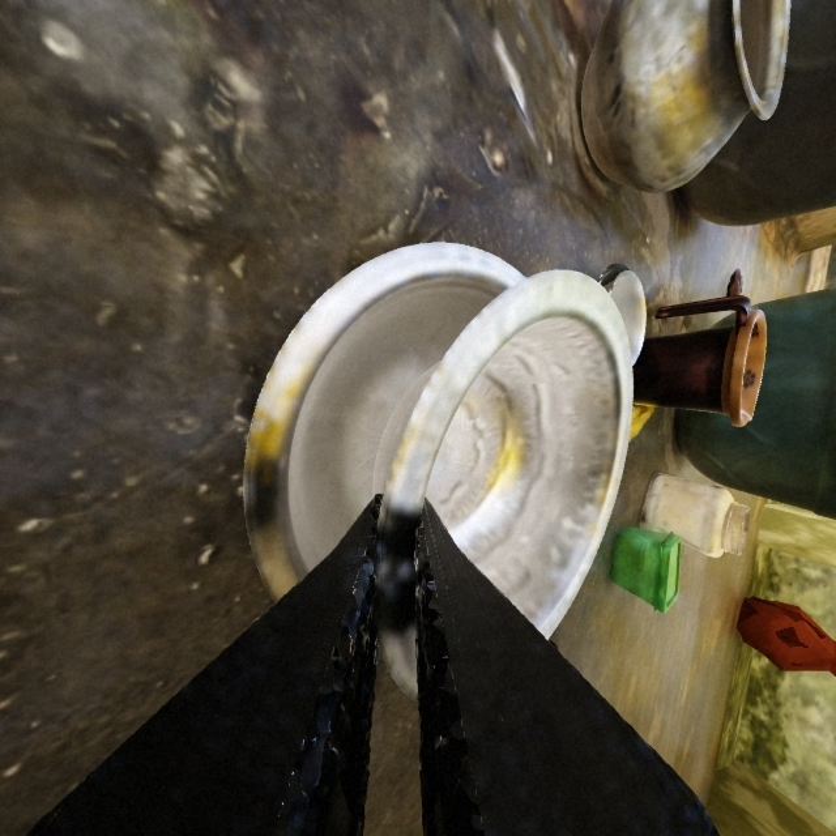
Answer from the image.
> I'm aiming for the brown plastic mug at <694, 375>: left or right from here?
Right.
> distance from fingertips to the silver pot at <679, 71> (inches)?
15.0 inches.
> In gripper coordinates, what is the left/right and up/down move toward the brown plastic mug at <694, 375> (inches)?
Right: 14.4 inches, then down: 1.6 inches.
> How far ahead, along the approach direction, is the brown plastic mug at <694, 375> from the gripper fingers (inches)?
10.1 inches.
